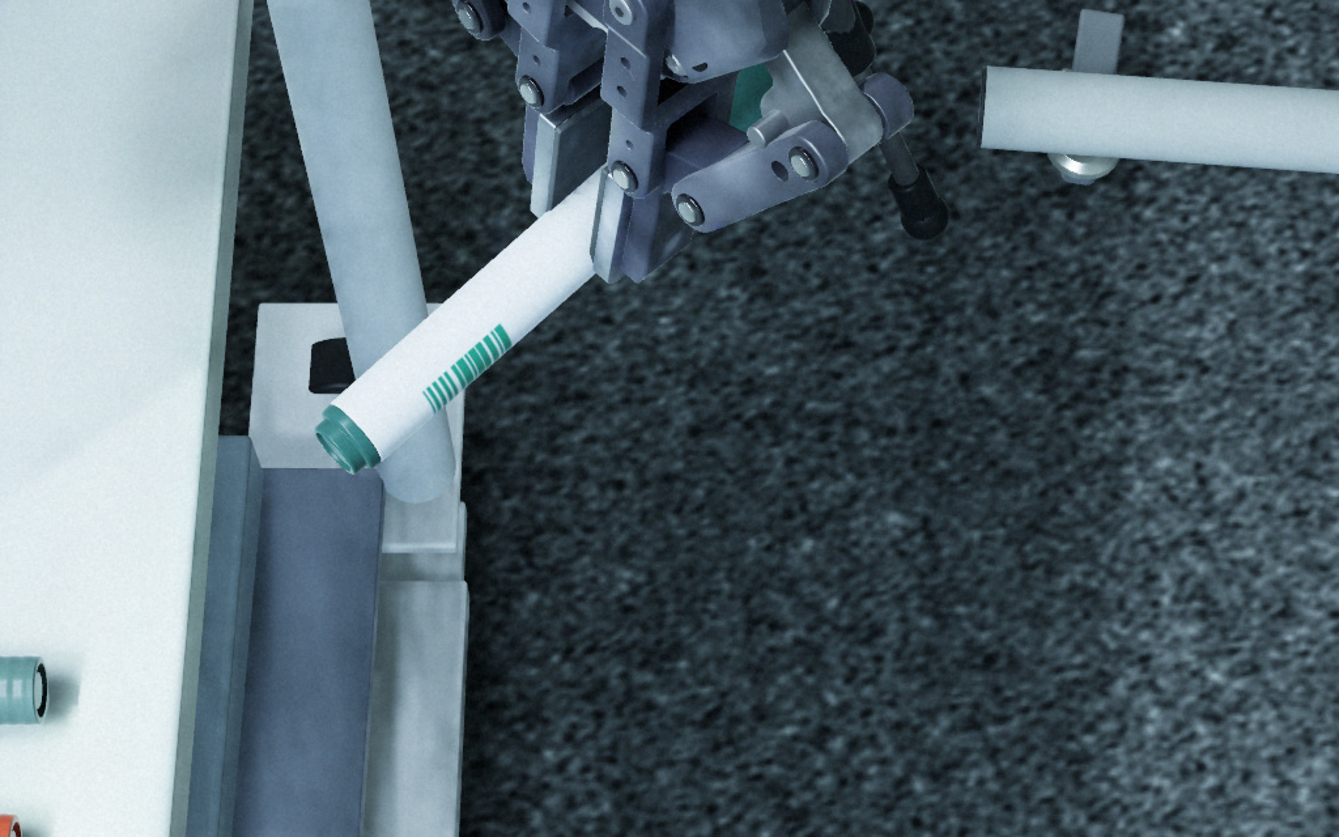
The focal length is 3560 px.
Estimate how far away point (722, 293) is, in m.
1.728
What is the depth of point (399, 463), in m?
1.598
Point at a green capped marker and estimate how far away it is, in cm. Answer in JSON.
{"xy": [413, 378], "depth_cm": 76.2}
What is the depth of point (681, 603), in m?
1.659
